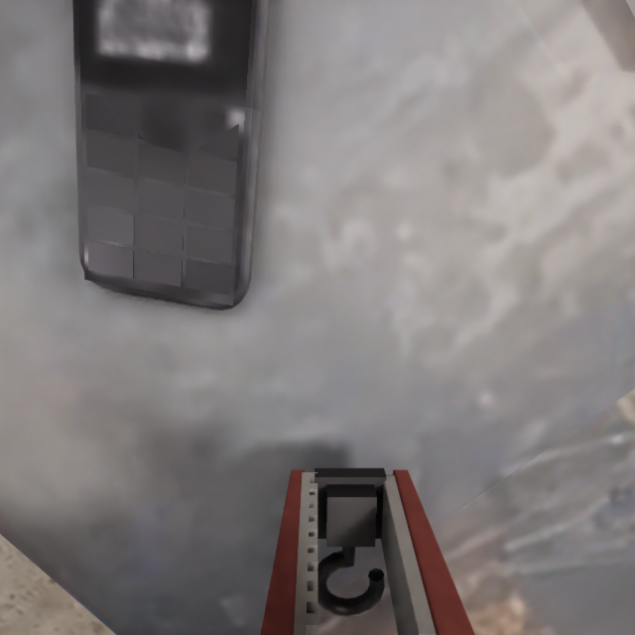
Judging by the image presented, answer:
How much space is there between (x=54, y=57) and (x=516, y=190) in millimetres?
137

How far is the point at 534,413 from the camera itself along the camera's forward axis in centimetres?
13.5

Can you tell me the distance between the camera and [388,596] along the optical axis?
0.496 feet

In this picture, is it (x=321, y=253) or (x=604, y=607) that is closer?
(x=321, y=253)

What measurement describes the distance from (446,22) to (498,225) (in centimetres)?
5.7

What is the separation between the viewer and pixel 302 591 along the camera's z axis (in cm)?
7.4

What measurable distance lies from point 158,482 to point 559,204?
158mm

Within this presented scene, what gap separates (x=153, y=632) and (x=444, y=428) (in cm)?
13.6

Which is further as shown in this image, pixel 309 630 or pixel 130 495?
pixel 130 495

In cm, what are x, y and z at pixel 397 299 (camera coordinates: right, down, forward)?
(2.5, -0.6, 12.8)

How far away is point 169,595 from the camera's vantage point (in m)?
0.15

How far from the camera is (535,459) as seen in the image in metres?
0.14

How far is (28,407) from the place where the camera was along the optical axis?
0.449 feet

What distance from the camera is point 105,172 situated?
108 millimetres

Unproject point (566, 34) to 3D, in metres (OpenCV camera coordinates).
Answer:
(0.068, -0.077, 0.111)

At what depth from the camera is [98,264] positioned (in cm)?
11.3

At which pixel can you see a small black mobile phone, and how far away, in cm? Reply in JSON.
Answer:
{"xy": [186, 213], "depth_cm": 11.0}

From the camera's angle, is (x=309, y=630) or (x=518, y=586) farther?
(x=518, y=586)
